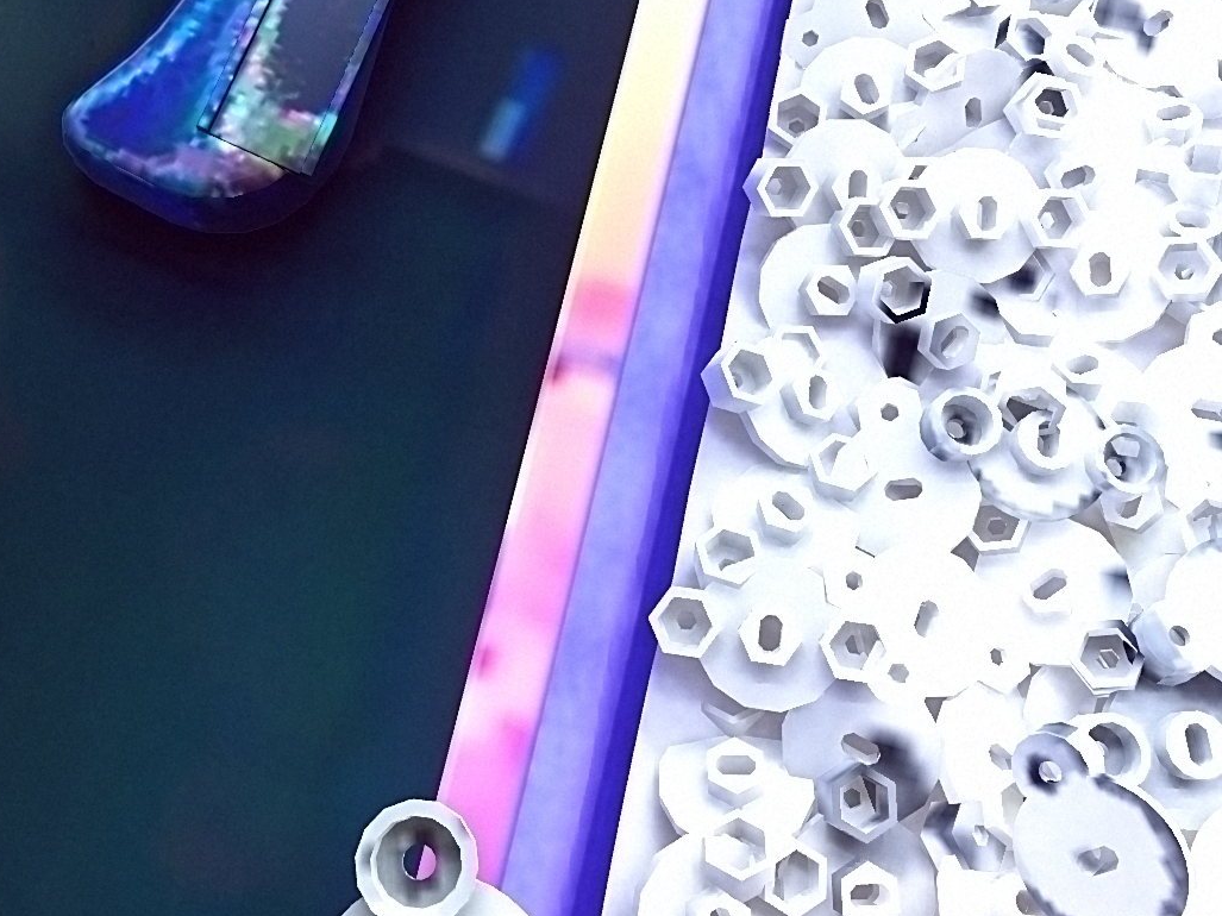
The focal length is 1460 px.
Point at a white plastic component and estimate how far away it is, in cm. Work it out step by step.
Position in the image: (1071, 451)
Opposite edges: (927, 448), (1164, 460)
Span in the image = sqrt((1164 - 927)^2 + (460 - 448)^2) = 237 px
Real span: about 2.8 cm
Distance from the camera = focal length * real span / span in the image = 1460 * 2.8 / 237 = 17.2 cm
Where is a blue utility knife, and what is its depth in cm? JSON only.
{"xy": [270, 60], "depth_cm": 21.5}
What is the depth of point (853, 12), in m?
0.212
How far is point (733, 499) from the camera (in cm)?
18.7
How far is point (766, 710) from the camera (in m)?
0.179
